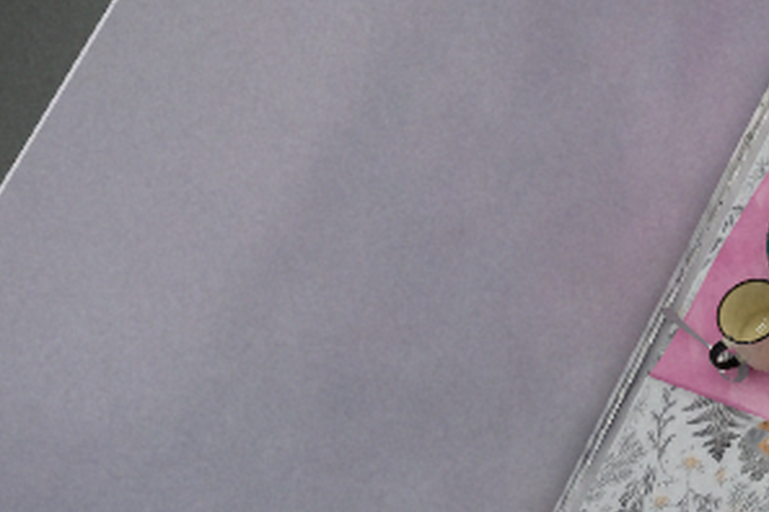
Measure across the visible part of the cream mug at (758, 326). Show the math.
Actual span ≈ 10.5 cm
Opposite edges: (756, 369), (761, 279)
Span in pixels = √((761 - 756)² + (369 - 279)²) = 90 px
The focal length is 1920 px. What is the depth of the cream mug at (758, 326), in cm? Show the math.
Distance = focal length × actual span / span in pixels = 1920 × 10.5 / 90 = 224.0 cm
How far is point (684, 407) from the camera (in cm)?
230.1
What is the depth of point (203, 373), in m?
1.788
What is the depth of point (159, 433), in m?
1.763
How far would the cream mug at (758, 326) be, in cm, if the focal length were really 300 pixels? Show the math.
Distance = focal length × actual span / span in pixels = 300 × 10.5 / 90 = 35.0 cm
